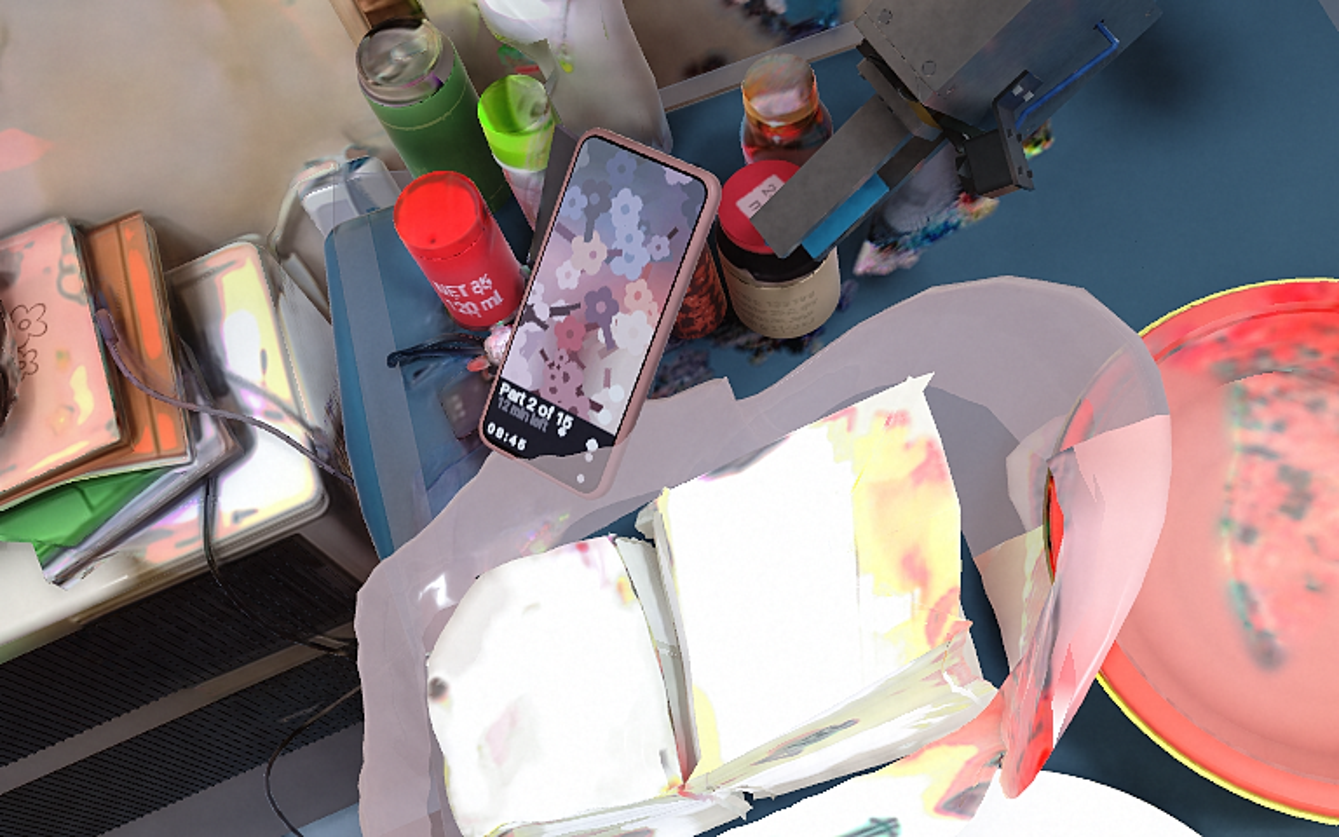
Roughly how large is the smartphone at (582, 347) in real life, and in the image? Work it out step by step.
Real size ≈ 15.7 cm
Endpoints: (543, 454), (657, 150)
Apparent size = √((657 - 543)² + (454 - 150)²) = 325 px
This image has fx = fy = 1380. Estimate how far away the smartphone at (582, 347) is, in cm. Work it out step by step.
Depth = focal length · real size / apparent size = 1380 · 15.7 / 325 = 66.7 cm
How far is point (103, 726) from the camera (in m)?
1.023
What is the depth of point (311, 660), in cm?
106.1
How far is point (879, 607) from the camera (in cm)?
54.3
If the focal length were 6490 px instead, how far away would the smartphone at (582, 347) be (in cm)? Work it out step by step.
Depth = focal length · real size / apparent size = 6490 · 15.7 / 325 = 313.5 cm
